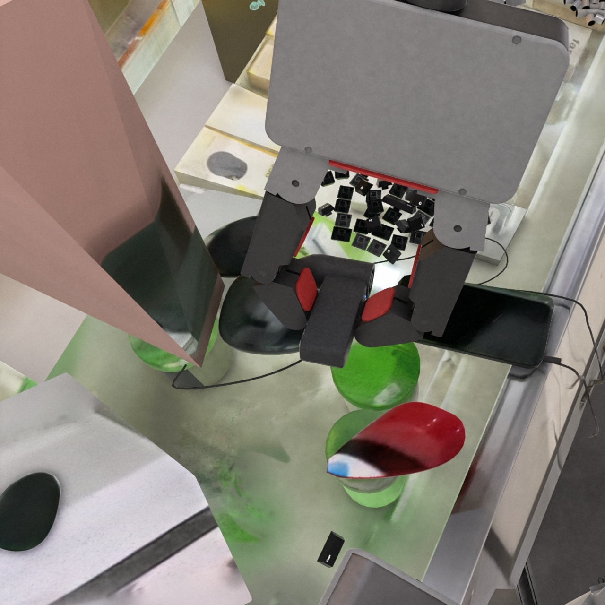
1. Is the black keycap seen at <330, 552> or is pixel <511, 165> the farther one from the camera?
the black keycap seen at <330, 552>
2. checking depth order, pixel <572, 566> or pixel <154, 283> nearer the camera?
pixel <154, 283>
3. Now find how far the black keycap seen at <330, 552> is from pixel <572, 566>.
550 millimetres
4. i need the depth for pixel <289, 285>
580 millimetres
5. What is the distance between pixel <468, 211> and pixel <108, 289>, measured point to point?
347 millimetres
